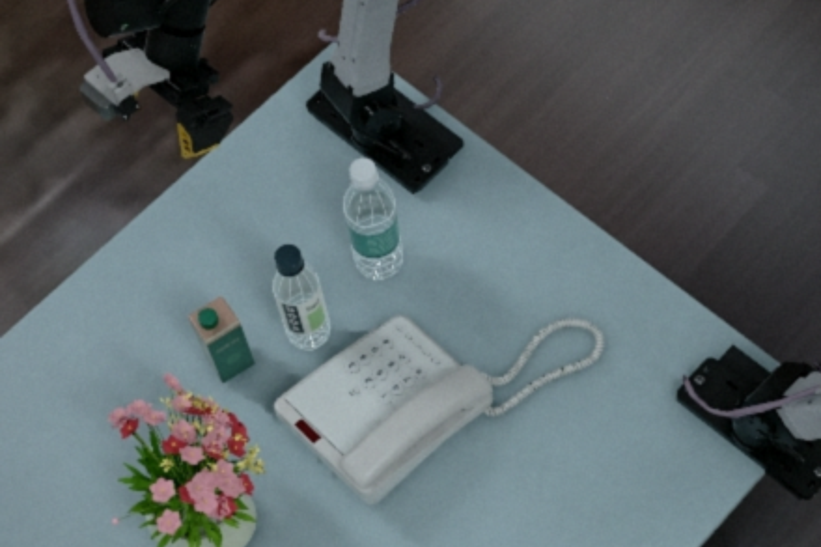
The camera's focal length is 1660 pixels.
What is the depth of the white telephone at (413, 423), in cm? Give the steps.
Actual size ≈ 4.2 cm
Endpoints: (401, 407), (423, 436)
Size in the image = √((423 − 401)² + (436 − 407)²) = 36 px
Depth = focal length × actual size / size in the image = 1660 × 4.2 / 36 = 193.7 cm
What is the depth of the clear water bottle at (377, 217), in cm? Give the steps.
Actual size ≈ 6.0 cm
Endpoints: (347, 223), (397, 214)
Size in the image = √((397 − 347)² + (223 − 214)²) = 51 px
Depth = focal length × actual size / size in the image = 1660 × 6.0 / 51 = 195.3 cm
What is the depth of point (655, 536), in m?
1.90
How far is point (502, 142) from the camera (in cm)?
301.0
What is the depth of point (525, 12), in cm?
313.8
